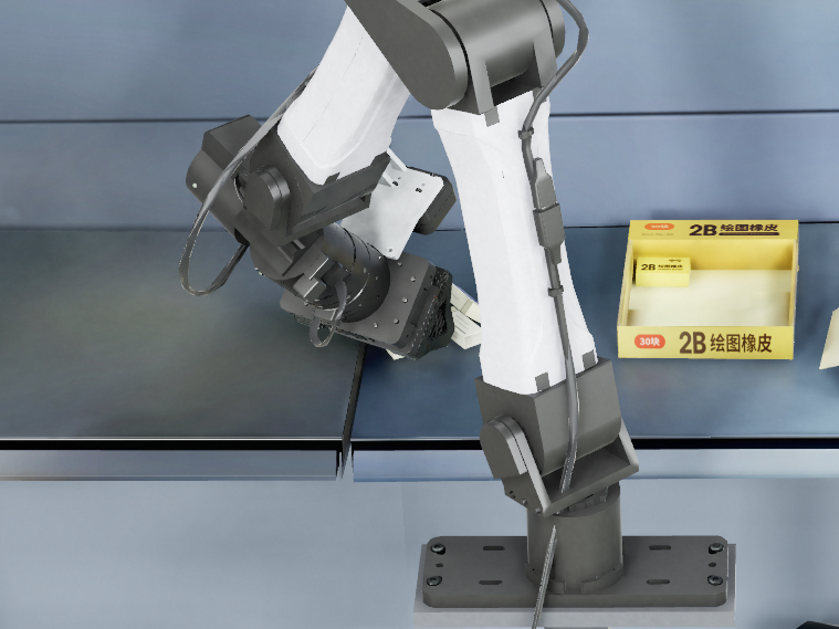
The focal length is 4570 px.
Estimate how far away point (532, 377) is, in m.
2.92
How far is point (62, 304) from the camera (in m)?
3.37
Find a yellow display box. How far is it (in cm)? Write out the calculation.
Pixel: (750, 308)
Endpoints: (621, 289), (796, 289)
Size in pixels = 796 - 621 = 175 px
True size ≈ 12.7 cm
Distance = focal length · true size / size in pixels = 4570 · 12.7 / 175 = 331.7 cm
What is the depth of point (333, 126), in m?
3.00
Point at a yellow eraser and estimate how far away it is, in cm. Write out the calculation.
Pixel: (649, 266)
Endpoints: (635, 272), (689, 272)
Size in pixels = 689 - 635 = 54 px
True size ≈ 3.9 cm
Distance = focal length · true size / size in pixels = 4570 · 3.9 / 54 = 330.1 cm
